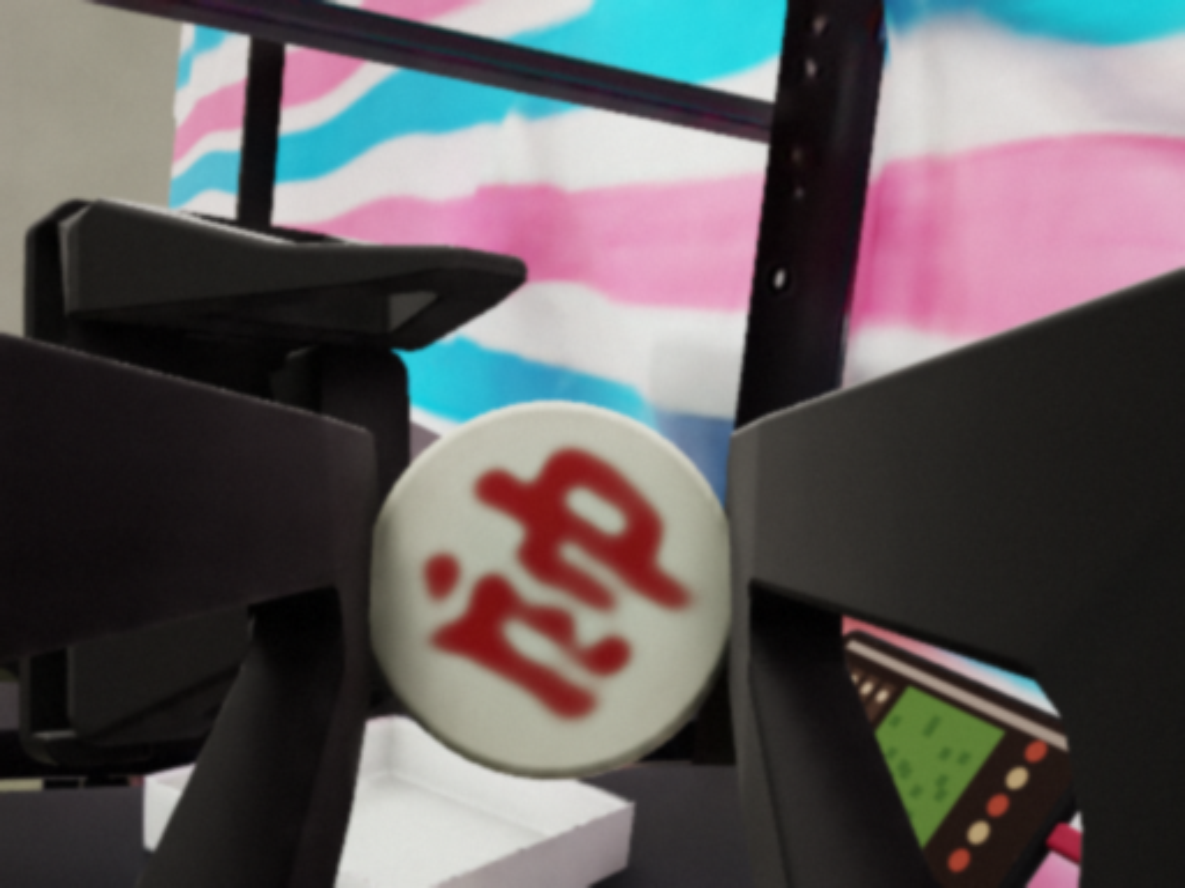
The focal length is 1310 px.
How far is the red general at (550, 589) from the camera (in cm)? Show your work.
True size ≈ 2.6 cm
Edges: (550, 400), (550, 779)
Size in pixels = 779 - 400 = 379 px
Distance = focal length × true size / size in pixels = 1310 × 2.6 / 379 = 9.0 cm
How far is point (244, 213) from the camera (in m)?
1.764
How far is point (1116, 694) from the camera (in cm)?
3.0
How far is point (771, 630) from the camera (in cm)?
8.0
